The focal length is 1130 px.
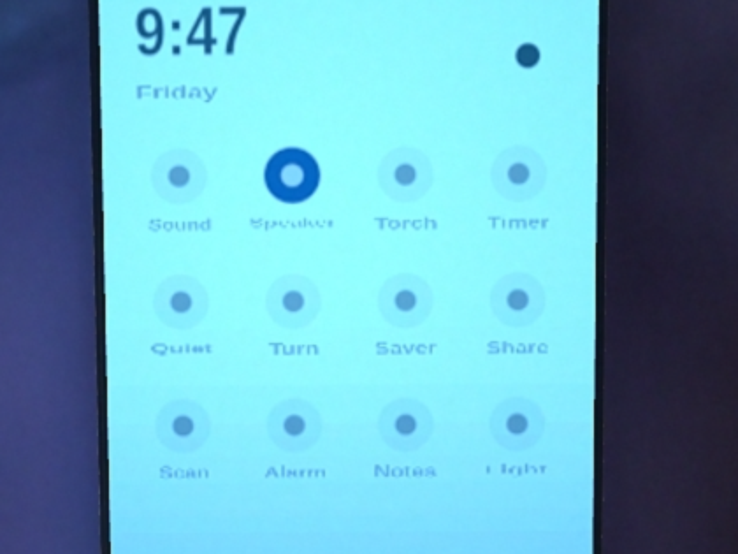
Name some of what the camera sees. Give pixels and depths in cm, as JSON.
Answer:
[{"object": "smartphone", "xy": [260, 368], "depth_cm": 15.8}]

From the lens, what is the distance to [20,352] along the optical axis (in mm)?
164

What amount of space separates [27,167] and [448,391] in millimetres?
68

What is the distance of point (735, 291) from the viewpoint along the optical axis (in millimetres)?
171

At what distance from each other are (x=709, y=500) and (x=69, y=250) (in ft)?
0.336

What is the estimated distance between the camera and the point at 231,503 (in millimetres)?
159

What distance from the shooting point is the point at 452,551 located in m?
0.162

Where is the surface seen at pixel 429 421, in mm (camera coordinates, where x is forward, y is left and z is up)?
(160, -8, -20)

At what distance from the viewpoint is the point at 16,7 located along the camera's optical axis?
15.8 centimetres

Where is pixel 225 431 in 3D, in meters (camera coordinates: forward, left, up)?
(0.158, 0.020, -0.022)

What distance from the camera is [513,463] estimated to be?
0.527ft

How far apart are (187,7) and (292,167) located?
2.6 centimetres

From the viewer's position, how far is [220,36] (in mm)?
152

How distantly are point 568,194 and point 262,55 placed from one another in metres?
0.046

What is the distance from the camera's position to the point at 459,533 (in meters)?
0.161
